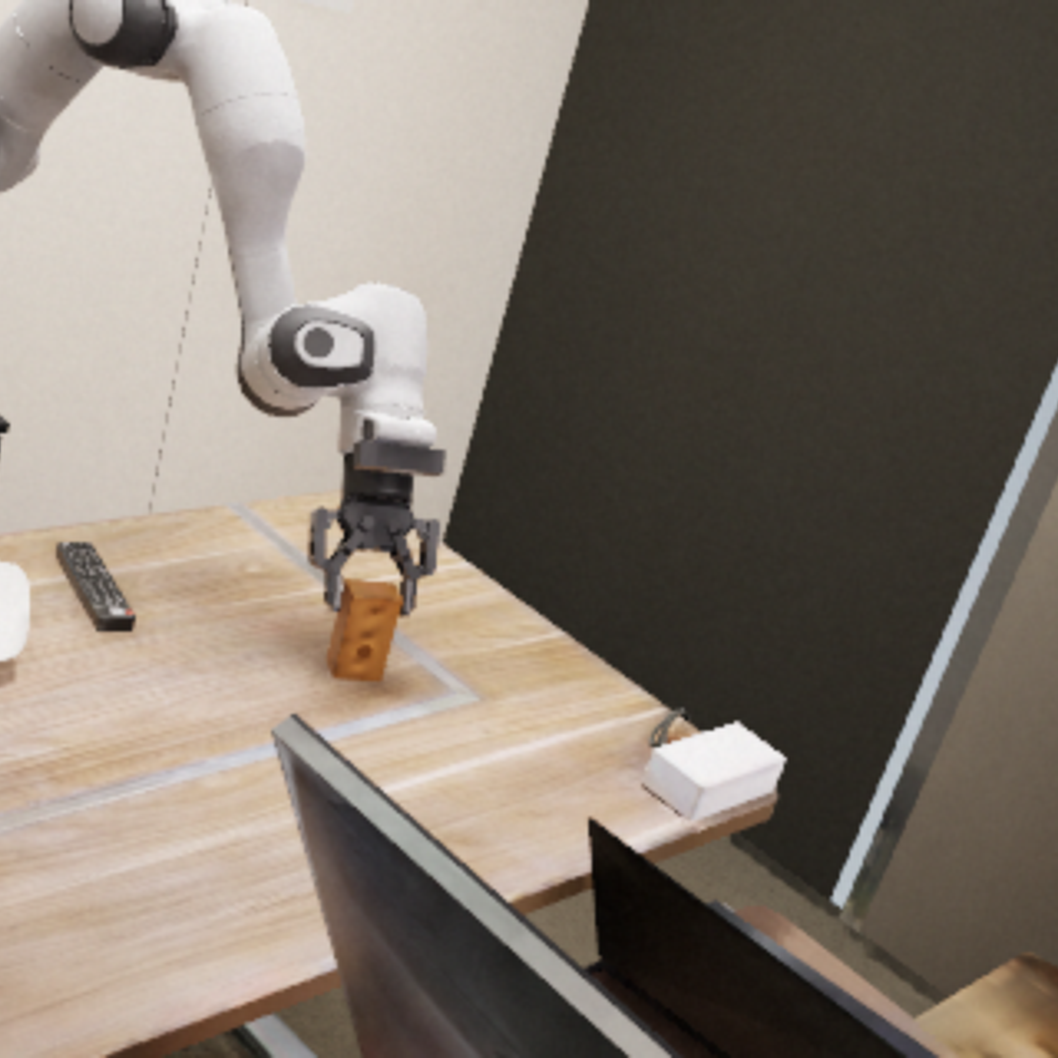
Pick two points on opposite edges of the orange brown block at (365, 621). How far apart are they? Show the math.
Physical span ≈ 10.9 cm
Edges: (351, 680), (376, 582)
Span in pixels = sqrt((376 - 351)^2 + (680 - 582)^2) = 101 px
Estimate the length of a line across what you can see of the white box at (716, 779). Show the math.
Physical span ≈ 8.0 cm
Edges: (701, 734), (726, 809)
Span in pixels = sqrt((726 - 701)^2 + (809 - 734)^2) = 79 px
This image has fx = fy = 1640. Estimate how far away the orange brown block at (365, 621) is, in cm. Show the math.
Distance = focal length * physical span / span in pixels = 1640 * 10.9 / 101 = 177.0 cm
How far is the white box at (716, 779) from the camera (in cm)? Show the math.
Distance = focal length * physical span / span in pixels = 1640 * 8.0 / 79 = 166.1 cm
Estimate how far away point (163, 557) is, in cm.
187.8
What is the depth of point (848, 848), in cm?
306.8
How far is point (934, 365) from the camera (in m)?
2.821
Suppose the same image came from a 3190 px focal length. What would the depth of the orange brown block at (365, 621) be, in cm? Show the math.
Distance = focal length * physical span / span in pixels = 3190 * 10.9 / 101 = 344.3 cm
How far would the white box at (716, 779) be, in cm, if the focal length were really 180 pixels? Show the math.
Distance = focal length * physical span / span in pixels = 180 * 8.0 / 79 = 18.2 cm
